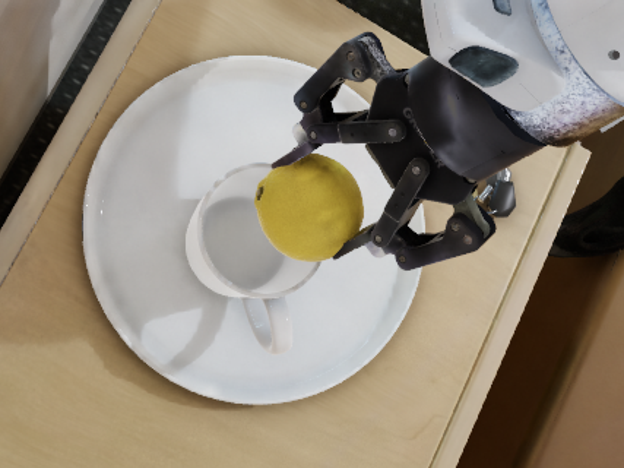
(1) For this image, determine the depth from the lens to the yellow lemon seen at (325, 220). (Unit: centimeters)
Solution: 64.1 cm
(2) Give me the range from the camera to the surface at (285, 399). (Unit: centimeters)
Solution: 78.9 cm
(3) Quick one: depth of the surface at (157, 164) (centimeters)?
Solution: 80.1 cm
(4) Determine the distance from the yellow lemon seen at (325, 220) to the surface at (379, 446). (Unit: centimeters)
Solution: 26.0 cm
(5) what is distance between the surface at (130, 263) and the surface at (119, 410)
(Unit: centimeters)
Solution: 10.8 cm
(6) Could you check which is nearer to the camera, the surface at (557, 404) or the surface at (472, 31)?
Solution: the surface at (472, 31)
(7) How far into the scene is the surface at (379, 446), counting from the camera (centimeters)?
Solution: 82.8 cm
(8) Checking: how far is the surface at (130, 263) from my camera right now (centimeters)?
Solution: 78.7 cm
